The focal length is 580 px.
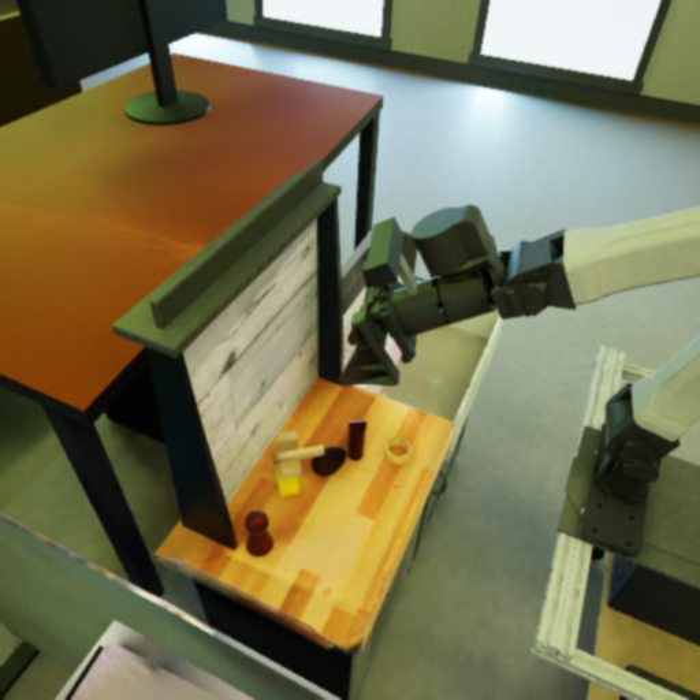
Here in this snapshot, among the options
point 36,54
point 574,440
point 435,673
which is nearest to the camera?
point 36,54

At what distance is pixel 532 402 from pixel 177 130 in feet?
3.964

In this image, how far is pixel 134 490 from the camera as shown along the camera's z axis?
144.7cm

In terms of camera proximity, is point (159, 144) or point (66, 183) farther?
point (159, 144)

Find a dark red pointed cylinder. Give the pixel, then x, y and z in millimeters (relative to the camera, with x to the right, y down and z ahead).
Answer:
(357,440), at (11, 134, 848)

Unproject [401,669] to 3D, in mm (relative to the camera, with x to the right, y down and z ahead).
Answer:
(104, 647, 1169)

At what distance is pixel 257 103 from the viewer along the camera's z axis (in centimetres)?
144.9

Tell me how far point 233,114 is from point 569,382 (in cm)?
122.9

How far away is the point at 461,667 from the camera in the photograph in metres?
1.174

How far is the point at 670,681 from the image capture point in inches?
39.80

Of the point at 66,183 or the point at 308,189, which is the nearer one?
the point at 308,189

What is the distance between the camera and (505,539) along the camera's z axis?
54.52 inches

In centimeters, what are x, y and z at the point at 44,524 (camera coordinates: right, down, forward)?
(-72.7, 41.5, 137.1)

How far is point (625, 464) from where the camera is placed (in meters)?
0.690

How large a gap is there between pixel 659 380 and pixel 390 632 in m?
0.846

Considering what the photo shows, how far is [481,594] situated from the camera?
1286 millimetres

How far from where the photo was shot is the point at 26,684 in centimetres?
112.5

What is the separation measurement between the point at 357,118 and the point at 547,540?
1.119 meters

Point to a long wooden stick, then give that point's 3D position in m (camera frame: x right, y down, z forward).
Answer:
(315,449), at (-0.048, 0.136, 0.791)
